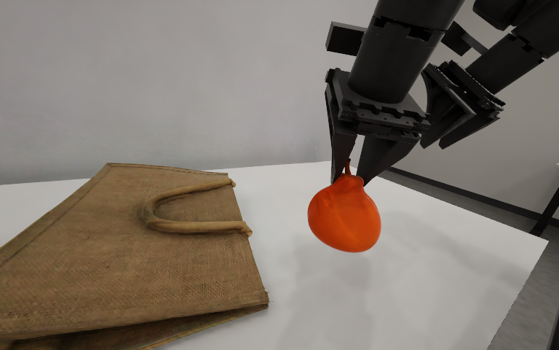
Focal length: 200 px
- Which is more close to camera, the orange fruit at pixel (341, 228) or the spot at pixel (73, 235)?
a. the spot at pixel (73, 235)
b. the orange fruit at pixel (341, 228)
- b. the orange fruit at pixel (341, 228)
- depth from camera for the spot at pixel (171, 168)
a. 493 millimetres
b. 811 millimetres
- a. 493 millimetres
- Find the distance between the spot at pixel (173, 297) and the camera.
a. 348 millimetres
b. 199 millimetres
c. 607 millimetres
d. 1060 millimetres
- b. 199 millimetres
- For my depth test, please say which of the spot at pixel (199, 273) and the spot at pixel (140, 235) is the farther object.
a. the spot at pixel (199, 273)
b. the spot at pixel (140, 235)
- b. the spot at pixel (140, 235)
